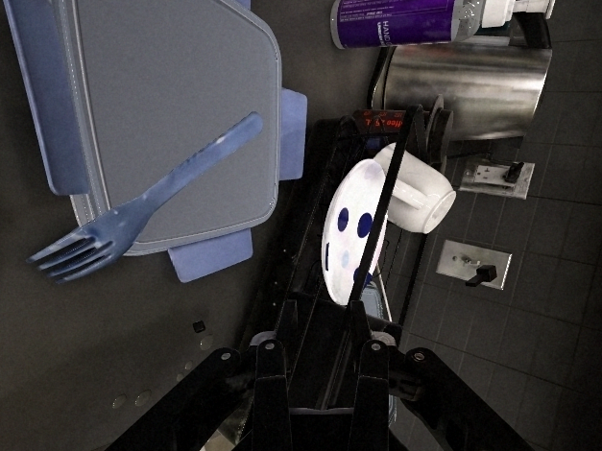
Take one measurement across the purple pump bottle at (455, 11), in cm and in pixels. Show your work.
True size: about 20.9 cm
Edge pixels: (330, 19), (553, 5)
Size in the image = sqrt((553 - 330)^2 + (19 - 5)^2) = 223 px
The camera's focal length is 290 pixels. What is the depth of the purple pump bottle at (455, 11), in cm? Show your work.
Distance = focal length * true size / size in the image = 290 * 20.9 / 223 = 27.2 cm
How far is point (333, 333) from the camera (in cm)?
25.3
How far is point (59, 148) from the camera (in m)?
0.127
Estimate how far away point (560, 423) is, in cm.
43.7
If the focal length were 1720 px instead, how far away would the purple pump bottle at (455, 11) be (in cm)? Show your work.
Distance = focal length * true size / size in the image = 1720 * 20.9 / 223 = 161.2 cm
